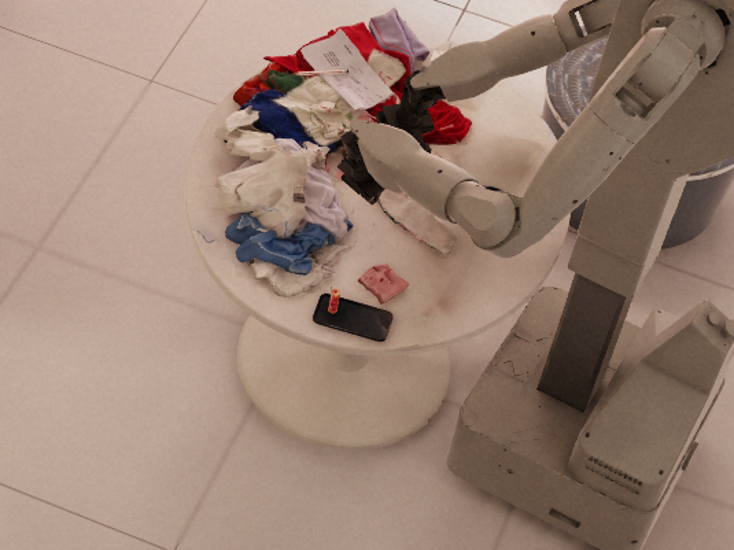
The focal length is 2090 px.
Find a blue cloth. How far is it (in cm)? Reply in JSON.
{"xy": [276, 253], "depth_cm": 436.8}
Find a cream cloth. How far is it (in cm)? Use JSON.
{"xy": [279, 199], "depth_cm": 438.2}
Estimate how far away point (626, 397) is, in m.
4.608
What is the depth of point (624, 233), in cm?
432.2
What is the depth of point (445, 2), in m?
6.017
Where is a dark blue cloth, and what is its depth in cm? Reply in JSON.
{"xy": [276, 114], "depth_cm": 457.3}
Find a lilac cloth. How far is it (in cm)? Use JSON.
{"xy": [393, 33], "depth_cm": 482.0}
